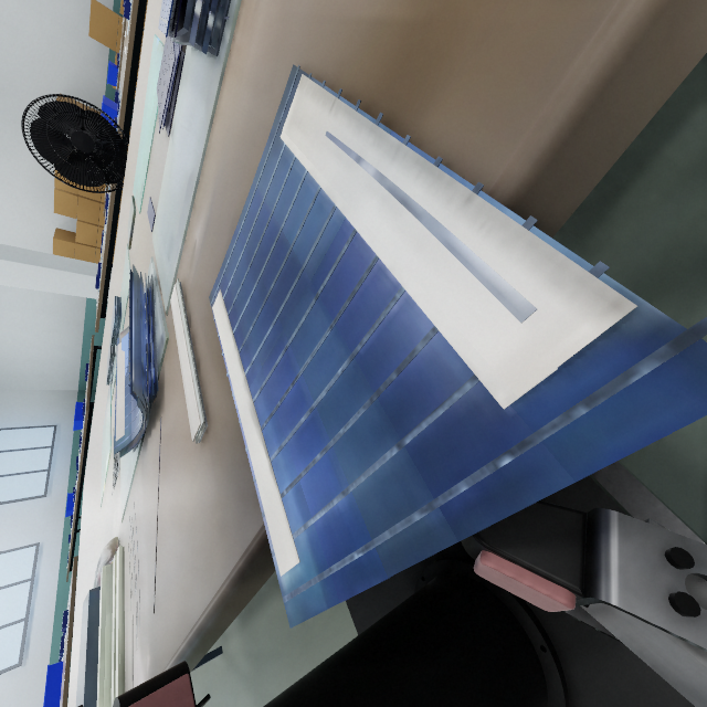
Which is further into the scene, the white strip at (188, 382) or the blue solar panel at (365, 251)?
white strip
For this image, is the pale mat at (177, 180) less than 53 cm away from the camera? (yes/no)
yes
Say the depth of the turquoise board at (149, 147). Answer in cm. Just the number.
62.2
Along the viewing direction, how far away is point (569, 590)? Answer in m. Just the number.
0.068
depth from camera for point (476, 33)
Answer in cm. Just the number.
8.1
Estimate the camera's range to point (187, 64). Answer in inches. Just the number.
14.8
